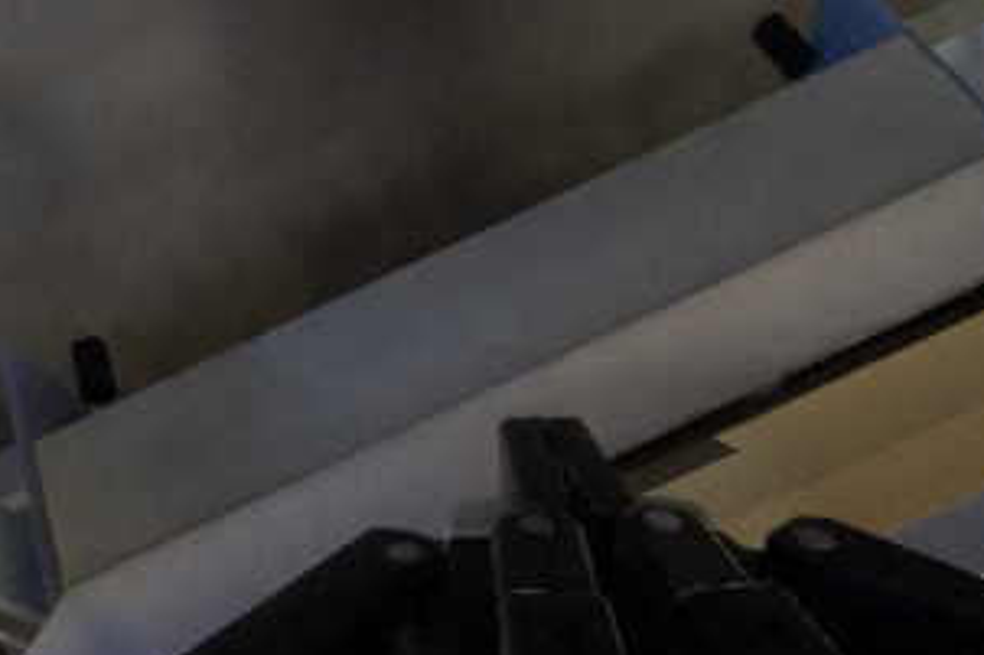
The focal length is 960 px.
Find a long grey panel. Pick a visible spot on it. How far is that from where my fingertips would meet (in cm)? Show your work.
Where the fingertips would meet: at (542, 465), depth: about 17.4 cm
Long grey panel: at (197, 422), depth: about 69.0 cm
Forward = object depth - fingertip depth = 69.0 - 17.4 = 51.6 cm
Right of the fingertips: about -17.6 cm
Down from the fingertips: about 2.5 cm
Distance = sqrt(forward^2 + right^2 + down^2) = sqrt(51.6^2 + (-17.6)^2 + 2.5^2) = 54.6 cm
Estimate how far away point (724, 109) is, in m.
0.936
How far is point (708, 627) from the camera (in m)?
0.101
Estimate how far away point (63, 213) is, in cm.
73.5
